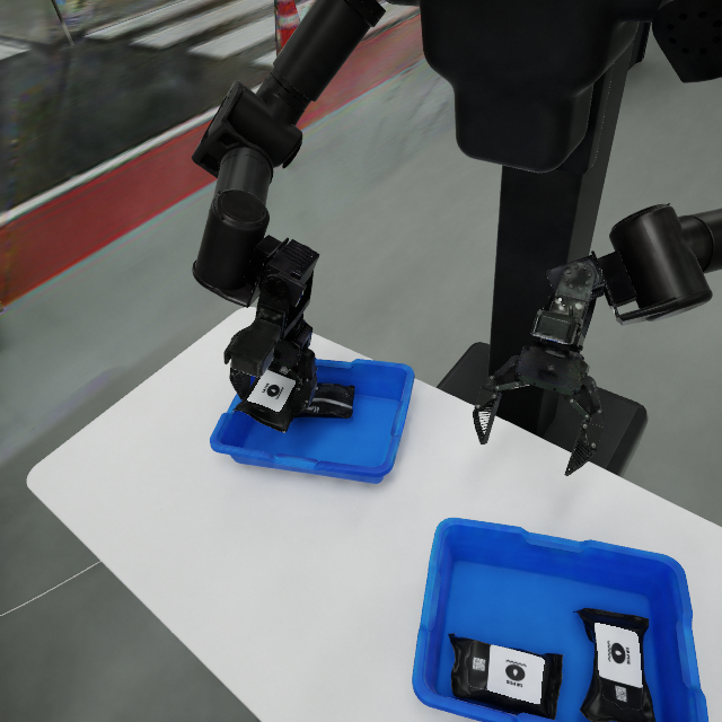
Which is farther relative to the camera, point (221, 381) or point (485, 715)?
point (221, 381)

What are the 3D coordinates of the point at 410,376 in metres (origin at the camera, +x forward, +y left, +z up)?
(0.992, -0.087, -0.027)

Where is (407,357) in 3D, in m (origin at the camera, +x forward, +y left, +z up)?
(2.217, -0.187, 0.016)

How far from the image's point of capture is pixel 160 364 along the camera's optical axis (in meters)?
2.34

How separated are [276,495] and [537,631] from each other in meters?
0.45

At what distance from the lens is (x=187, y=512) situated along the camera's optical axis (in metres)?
0.94

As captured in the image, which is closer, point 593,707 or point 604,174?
point 593,707

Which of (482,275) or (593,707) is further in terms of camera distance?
(482,275)

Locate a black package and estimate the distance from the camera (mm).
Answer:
[533,690], 672 mm

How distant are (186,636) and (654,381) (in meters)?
1.80

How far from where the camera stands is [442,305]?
95.14 inches

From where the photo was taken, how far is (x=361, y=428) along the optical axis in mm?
1021

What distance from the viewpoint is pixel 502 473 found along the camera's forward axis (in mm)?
925

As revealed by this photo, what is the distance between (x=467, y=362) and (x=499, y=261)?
2.150ft

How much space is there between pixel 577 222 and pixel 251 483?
2.483 feet

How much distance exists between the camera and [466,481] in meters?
0.92

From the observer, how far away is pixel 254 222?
2.258 feet

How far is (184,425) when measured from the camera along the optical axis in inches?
42.36
